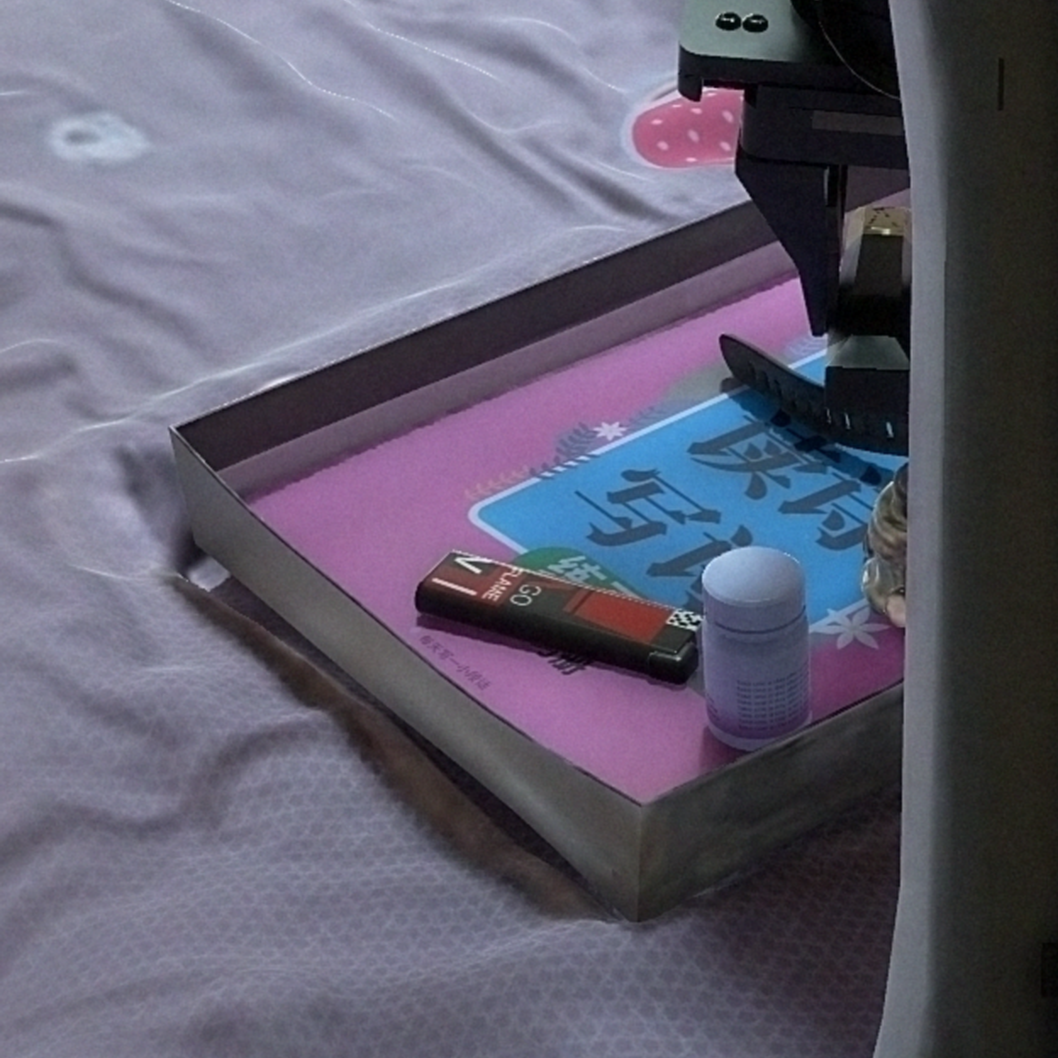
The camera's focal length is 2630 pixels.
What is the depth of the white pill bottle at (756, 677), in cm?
66.4
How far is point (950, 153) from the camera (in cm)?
25.8
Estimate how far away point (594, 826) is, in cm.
61.9
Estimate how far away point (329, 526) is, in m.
0.763
